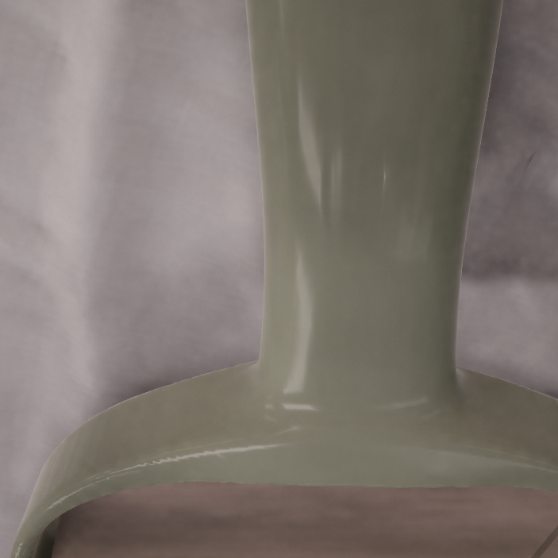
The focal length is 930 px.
In three-dimensional space, how far apart are the spot at pixel <480, 309> and the spot at pixel <104, 516> in meters? Round it.
Answer:
0.08
How far off is the spot at pixel <234, 497> from whoever took this picture in meters? Round it.
Answer:
0.17
If I drew a straight line from the spot at pixel <234, 497> to the spot at pixel <183, 125>, how long would it be in meters? Round it.
Answer:
0.07
How far away from the viewer does the spot at pixel <480, 309> sit in meters? Round it.
Answer:
0.17
What's the range from the camera to the spot at pixel <123, 67> in meters? Round it.
Answer:
0.14
